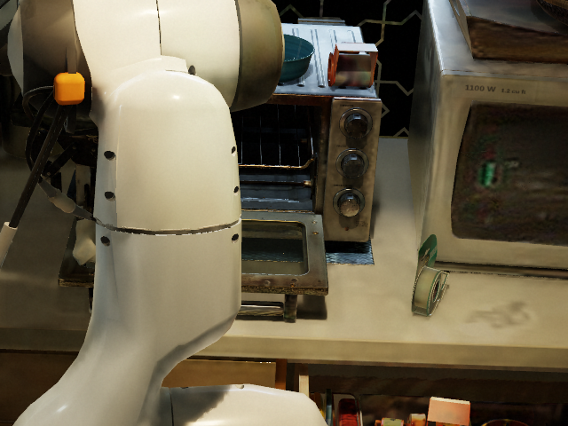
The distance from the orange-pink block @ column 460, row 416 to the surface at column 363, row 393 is 0.20 m.
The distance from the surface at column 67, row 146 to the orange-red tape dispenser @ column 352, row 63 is 0.40 m.
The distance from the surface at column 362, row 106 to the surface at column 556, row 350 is 0.41 m.
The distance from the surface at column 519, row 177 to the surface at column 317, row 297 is 0.32 m.
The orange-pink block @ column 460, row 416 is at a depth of 1.54 m.
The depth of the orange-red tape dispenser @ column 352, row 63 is 1.57 m.
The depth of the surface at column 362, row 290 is 1.60 m.
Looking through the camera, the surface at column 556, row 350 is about 1.50 m away.
